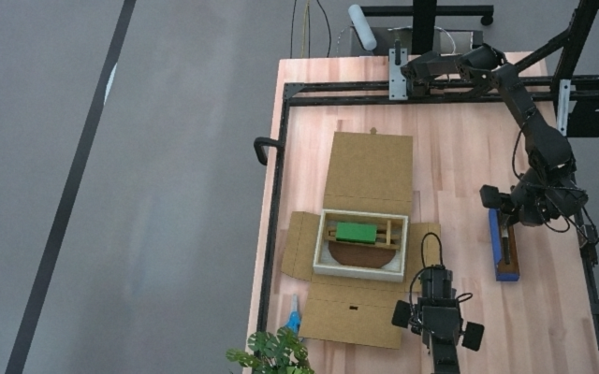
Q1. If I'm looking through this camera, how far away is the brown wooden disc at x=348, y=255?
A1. 1.43 m

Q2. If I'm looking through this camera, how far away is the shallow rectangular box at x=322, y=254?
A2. 1.44 m

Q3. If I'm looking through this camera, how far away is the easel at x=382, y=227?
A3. 1.45 m

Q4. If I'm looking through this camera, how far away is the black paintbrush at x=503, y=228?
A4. 1.38 m

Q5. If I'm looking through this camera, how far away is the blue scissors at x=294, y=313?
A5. 1.37 m

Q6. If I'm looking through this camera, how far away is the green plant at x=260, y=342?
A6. 1.19 m

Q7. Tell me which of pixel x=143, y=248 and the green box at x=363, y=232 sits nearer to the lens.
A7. The green box at x=363, y=232

